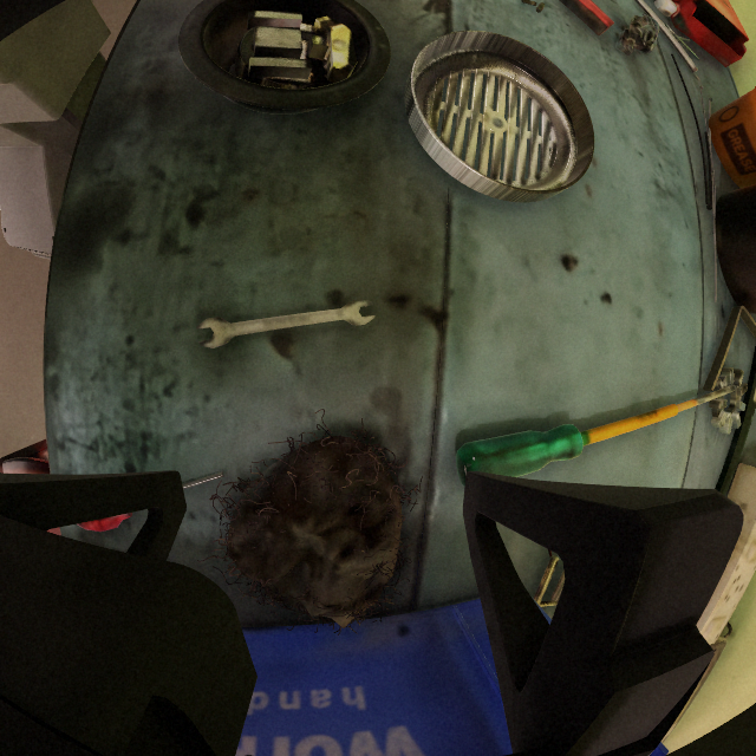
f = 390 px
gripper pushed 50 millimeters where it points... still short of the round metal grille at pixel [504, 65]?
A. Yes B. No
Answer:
A
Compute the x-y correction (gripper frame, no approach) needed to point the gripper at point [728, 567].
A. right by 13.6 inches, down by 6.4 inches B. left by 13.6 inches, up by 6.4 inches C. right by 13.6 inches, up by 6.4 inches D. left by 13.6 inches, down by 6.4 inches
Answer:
A
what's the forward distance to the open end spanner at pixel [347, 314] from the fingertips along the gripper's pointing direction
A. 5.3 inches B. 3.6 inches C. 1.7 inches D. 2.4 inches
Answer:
B
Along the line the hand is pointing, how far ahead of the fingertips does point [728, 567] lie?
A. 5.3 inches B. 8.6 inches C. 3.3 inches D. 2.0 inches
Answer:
C
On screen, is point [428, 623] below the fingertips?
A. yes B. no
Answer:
A
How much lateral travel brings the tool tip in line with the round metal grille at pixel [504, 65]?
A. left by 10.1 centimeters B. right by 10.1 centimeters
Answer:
B
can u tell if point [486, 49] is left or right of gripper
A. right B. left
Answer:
A
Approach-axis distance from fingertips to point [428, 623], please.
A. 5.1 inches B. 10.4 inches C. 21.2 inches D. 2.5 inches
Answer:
D
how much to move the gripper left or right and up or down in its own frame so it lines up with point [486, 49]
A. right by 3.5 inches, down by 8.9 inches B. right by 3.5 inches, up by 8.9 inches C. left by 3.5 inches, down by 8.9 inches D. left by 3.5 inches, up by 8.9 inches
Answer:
B
